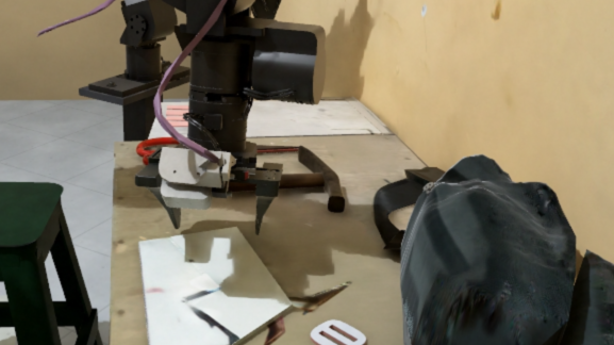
additional distance the green stool at pixel [16, 249] beyond the brown wooden handled hammer at pixel [330, 176] (centimeters) ... 24.0
additional distance the buckle at pixel [325, 343] beyond the dark bag at pixel [481, 250] (centimeters) ... 10.3
additional distance the point at [383, 186] beyond the white board at pixel [179, 275] (centimeters) ... 23.7
additional distance the point at [7, 191] beyond the point at [469, 195] (centimeters) ... 74.6
additional distance the point at [65, 193] beyond the point at [244, 147] (centimeters) ... 162.1
additional distance the point at [42, 166] beyond the point at [234, 76] (centimeters) ... 184.2
